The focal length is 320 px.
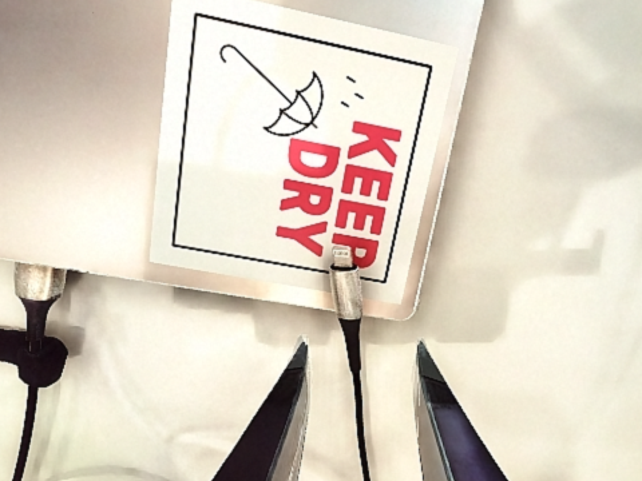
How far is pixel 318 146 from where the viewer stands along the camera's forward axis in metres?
0.107

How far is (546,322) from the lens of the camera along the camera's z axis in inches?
5.30

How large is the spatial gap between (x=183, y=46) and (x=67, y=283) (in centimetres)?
11.2

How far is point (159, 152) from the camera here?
114mm

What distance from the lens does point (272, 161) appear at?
110 millimetres

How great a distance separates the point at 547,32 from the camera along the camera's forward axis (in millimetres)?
107

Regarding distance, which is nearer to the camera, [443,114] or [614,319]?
[443,114]

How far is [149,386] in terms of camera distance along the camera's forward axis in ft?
0.536

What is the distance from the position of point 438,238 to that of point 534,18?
3.66 inches

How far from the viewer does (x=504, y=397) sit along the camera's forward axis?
0.478 feet

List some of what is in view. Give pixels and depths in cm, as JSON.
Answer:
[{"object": "charging plug", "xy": [344, 299], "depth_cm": 11.1}]

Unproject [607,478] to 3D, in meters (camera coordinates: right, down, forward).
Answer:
(0.145, 0.119, 0.150)

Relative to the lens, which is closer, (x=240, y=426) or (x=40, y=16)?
(x=40, y=16)

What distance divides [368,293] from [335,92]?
70 mm

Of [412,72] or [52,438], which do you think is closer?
[412,72]

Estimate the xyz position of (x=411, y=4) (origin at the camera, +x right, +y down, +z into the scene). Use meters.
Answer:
(0.029, -0.074, 0.093)

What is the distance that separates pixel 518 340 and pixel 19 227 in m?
0.197

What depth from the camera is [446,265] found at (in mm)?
134
